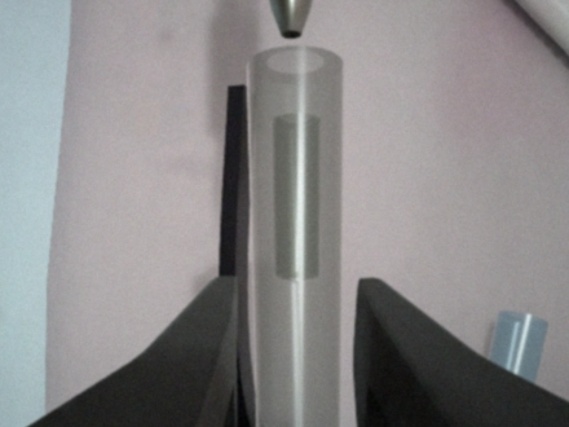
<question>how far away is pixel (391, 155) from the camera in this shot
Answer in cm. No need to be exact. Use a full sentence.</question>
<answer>Measured from the camera, pixel (391, 155) is 20 cm away.</answer>
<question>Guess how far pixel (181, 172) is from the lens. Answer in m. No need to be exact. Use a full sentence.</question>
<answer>The distance between the lens and pixel (181, 172) is 0.20 m.</answer>
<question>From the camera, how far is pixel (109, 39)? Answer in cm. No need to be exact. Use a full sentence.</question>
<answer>Pixel (109, 39) is at a depth of 21 cm.</answer>
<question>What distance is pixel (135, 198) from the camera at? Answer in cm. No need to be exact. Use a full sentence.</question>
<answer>Pixel (135, 198) has a depth from the camera of 20 cm.</answer>
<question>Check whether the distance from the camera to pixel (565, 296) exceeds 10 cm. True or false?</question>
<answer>True</answer>
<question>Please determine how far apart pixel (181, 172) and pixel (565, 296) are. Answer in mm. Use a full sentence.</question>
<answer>As the crow flies, pixel (181, 172) to pixel (565, 296) is 84 mm.</answer>
